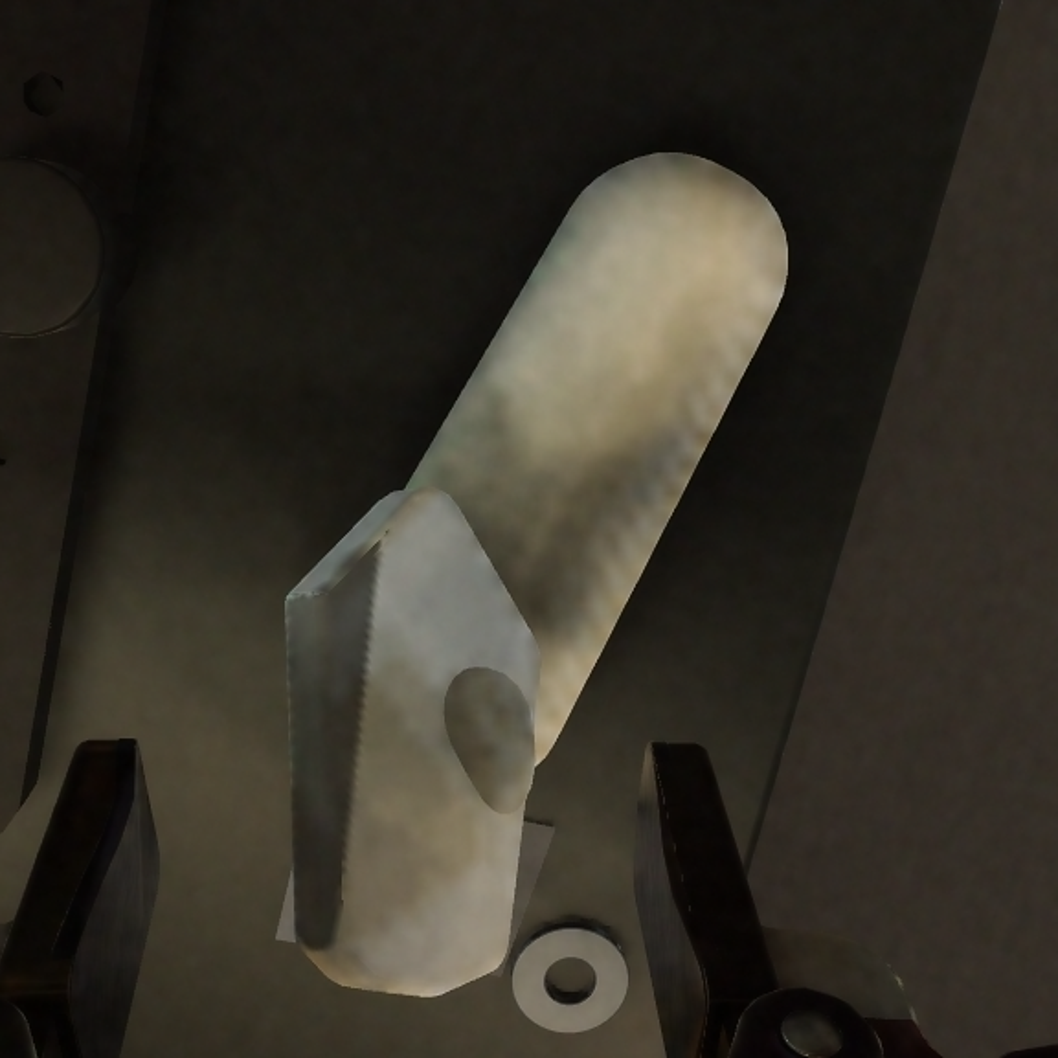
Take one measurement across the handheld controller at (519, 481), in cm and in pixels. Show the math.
Physical size ≈ 11.0 cm
Opposite edges: (316, 965), (658, 152)
Apparent size = √((658 - 316)² + (965 - 152)²) = 882 px
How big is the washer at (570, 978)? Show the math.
Physical size ≈ 2.0 cm
Opposite edges: (510, 978), (630, 978)
Apparent size = 630 - 510 = 120 px
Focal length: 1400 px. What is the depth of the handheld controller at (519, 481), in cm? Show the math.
Distance = focal length · physical size / apparent size = 1400 · 11.0 / 882 = 17.5 cm
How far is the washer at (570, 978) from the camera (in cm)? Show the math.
Distance = focal length · physical size / apparent size = 1400 · 2.0 / 120 = 23.3 cm
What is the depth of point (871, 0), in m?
0.202
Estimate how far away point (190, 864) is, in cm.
22.9
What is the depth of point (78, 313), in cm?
18.8
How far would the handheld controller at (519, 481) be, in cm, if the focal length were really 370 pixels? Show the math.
Distance = focal length · physical size / apparent size = 370 · 11.0 / 882 = 4.6 cm
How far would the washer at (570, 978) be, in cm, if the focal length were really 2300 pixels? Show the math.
Distance = focal length · physical size / apparent size = 2300 · 2.0 / 120 = 38.3 cm
